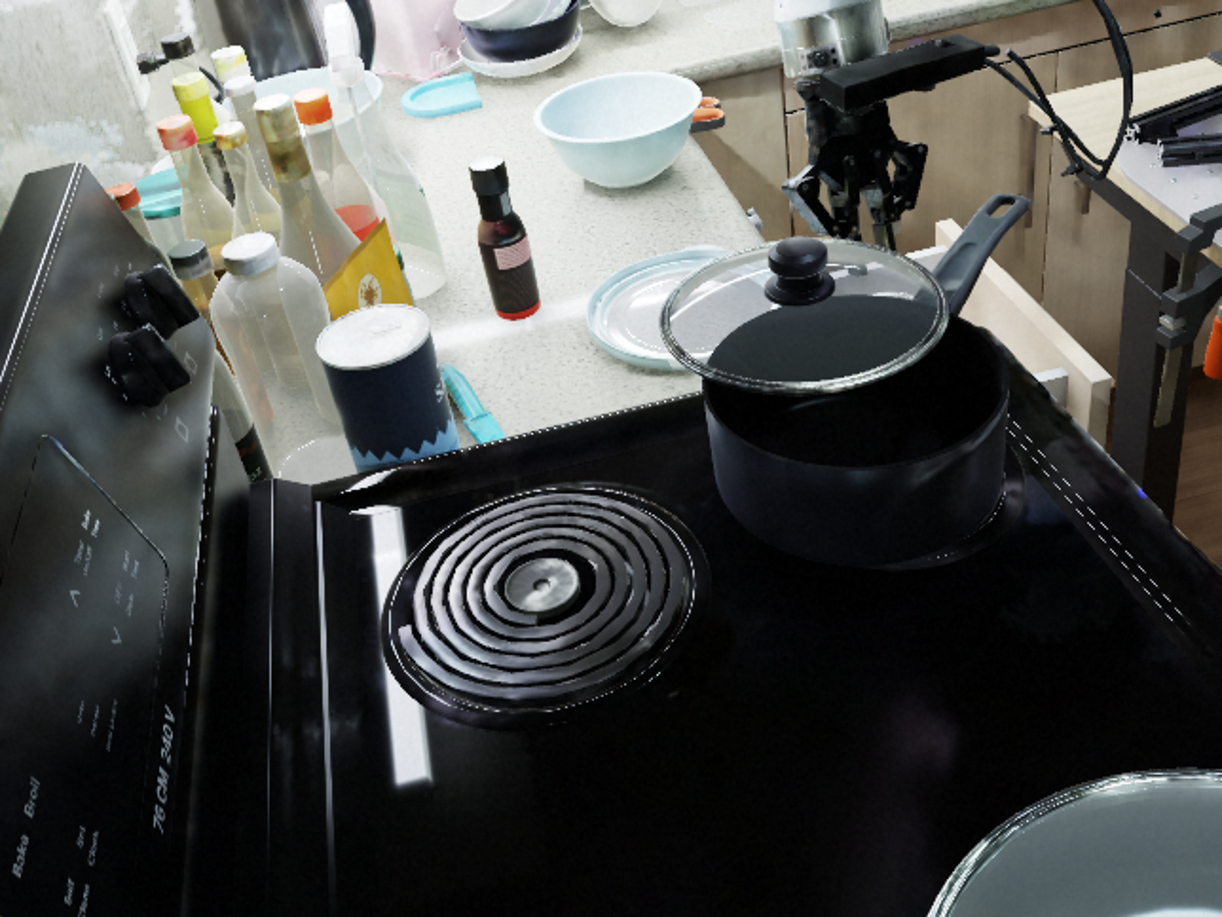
Prompt: 40 cm of clearance, enough for the light blue bowl at x=611, y=141?
[a] Yes
[b] No
Response: a

Prompt: Between the light blue bowl at x=611, y=141 and the blue salt can at x=393, y=346, which is further from where the shot was taken?
[a] the light blue bowl
[b] the blue salt can
Response: a

Prompt: What's the camera depth reading for the black saucepan at x=932, y=456?
[a] 126.5 cm
[b] 71.3 cm
Response: b

